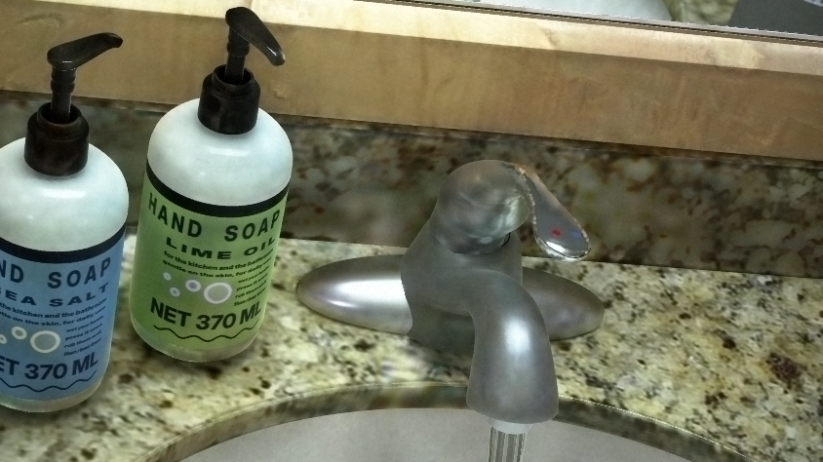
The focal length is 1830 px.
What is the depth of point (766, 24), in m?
0.941
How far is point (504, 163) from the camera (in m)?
0.883
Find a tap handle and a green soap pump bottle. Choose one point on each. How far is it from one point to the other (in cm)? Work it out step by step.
Tap handle: at (468, 213), depth ≈ 89.0 cm
Green soap pump bottle: at (184, 306), depth ≈ 86.3 cm
Difference across the image ≈ 14.3 cm
Depth difference = 89.0 - 86.3 = 2.7 cm
Total distance = √(difference across the image² + depth difference²) = √(14.3² + 2.7²) = 14.6 cm
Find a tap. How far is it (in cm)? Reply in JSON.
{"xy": [428, 288], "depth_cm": 91.5}
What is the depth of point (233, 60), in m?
0.814
